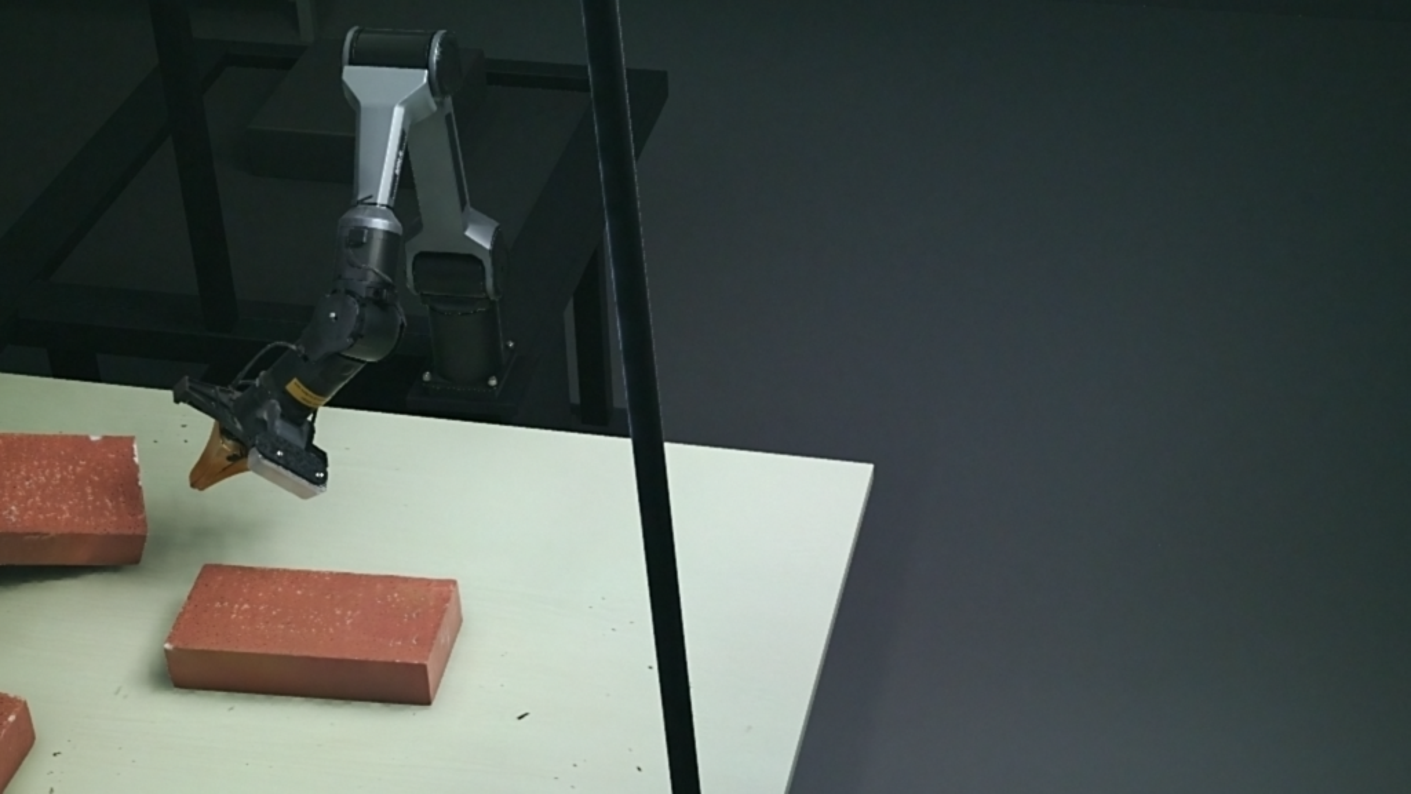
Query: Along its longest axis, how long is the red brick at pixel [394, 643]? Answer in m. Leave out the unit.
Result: 0.25
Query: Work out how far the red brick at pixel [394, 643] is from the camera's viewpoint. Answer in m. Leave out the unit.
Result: 2.04
